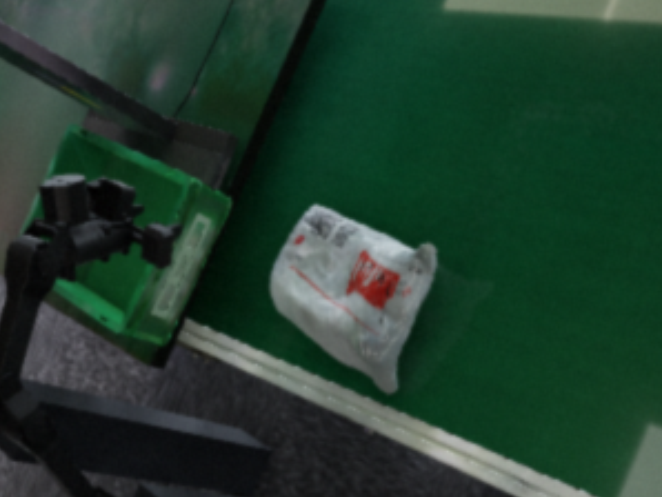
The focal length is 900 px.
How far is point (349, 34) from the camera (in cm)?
169.1
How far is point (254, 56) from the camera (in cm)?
170.4
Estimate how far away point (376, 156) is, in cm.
158.9
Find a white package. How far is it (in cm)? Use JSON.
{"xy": [334, 262], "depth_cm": 151.9}
